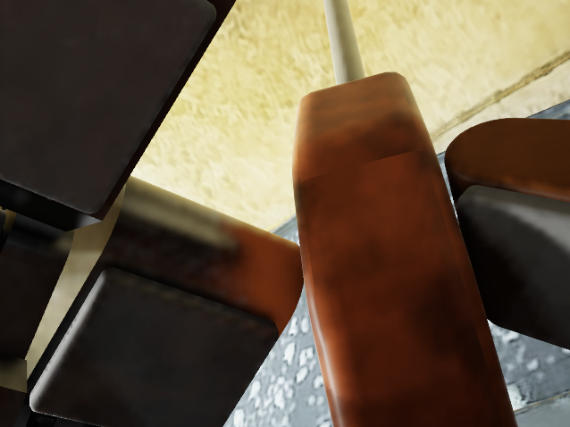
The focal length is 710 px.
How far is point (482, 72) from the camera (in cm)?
61.3
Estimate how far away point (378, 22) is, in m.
0.582
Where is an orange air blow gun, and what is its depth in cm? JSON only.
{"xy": [431, 354], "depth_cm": 8.2}
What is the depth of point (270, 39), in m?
0.598
